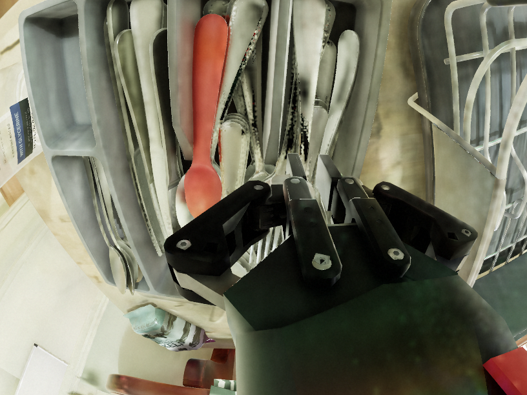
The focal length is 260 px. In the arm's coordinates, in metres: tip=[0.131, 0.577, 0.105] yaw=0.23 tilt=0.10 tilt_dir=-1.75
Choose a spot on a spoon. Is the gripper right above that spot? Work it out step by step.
Spoon: pixel (257, 8)
Spot straight below the gripper: (305, 159)
Error right in the picture ≈ -0.036 m
Error up in the picture ≈ 0.100 m
Picture right, in the arm's axes = (cos(yaw), sin(yaw)) = (cos(0.23), sin(0.23)) = (0.974, 0.228)
Picture up, in the arm's axes = (-sin(yaw), cos(yaw)) = (-0.228, 0.974)
Move = error right × picture right + error up × picture up = -0.036 × (0.974, 0.228) + 0.100 × (-0.228, 0.974) = (-0.058, 0.089) m
Target = tip + move = (0.131, 0.577) + (-0.058, 0.089) = (0.073, 0.666) m
Length of the move = √((-0.058)² + 0.089²) = 0.106 m
Lined up (within 0.02 m)? 0.106 ≥ 0.02, so no
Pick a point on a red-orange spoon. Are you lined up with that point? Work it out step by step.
Red-orange spoon: pixel (214, 37)
Spot straight below the gripper: (305, 159)
Error right in the picture ≈ -0.063 m
Error up in the picture ≈ 0.081 m
Picture right, in the arm's axes = (cos(yaw), sin(yaw)) = (cos(0.23), sin(0.23)) = (0.974, 0.228)
Picture up, in the arm's axes = (-sin(yaw), cos(yaw)) = (-0.228, 0.974)
Move = error right × picture right + error up × picture up = -0.063 × (0.974, 0.228) + 0.081 × (-0.228, 0.974) = (-0.080, 0.065) m
Target = tip + move = (0.131, 0.577) + (-0.080, 0.065) = (0.051, 0.642) m
Length of the move = √((-0.080)² + 0.065²) = 0.103 m
Lined up (within 0.02 m)? 0.103 ≥ 0.02, so no
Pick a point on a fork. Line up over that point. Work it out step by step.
Fork: pixel (305, 2)
Spot straight below the gripper: (305, 159)
Error right in the picture ≈ -0.006 m
Error up in the picture ≈ 0.105 m
Picture right, in the arm's axes = (cos(yaw), sin(yaw)) = (cos(0.23), sin(0.23)) = (0.974, 0.228)
Picture up, in the arm's axes = (-sin(yaw), cos(yaw)) = (-0.228, 0.974)
Move = error right × picture right + error up × picture up = -0.006 × (0.974, 0.228) + 0.105 × (-0.228, 0.974) = (-0.030, 0.101) m
Target = tip + move = (0.131, 0.577) + (-0.030, 0.101) = (0.101, 0.678) m
Length of the move = √((-0.030)² + 0.101²) = 0.105 m
Lined up to begin with (within 0.02 m)? 0.105 ≥ 0.02, so no
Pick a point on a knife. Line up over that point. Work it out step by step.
Knife: pixel (135, 89)
Spot straight below the gripper: (305, 159)
Error right in the picture ≈ -0.123 m
Error up in the picture ≈ 0.048 m
Picture right, in the arm's axes = (cos(yaw), sin(yaw)) = (cos(0.23), sin(0.23)) = (0.974, 0.228)
Picture up, in the arm's axes = (-sin(yaw), cos(yaw)) = (-0.228, 0.974)
Move = error right × picture right + error up × picture up = -0.123 × (0.974, 0.228) + 0.048 × (-0.228, 0.974) = (-0.131, 0.019) m
Target = tip + move = (0.131, 0.577) + (-0.131, 0.019) = (0.000, 0.596) m
Length of the move = √((-0.131)² + 0.019²) = 0.132 m
Lined up to begin with (within 0.02 m)? 0.132 ≥ 0.02, so no
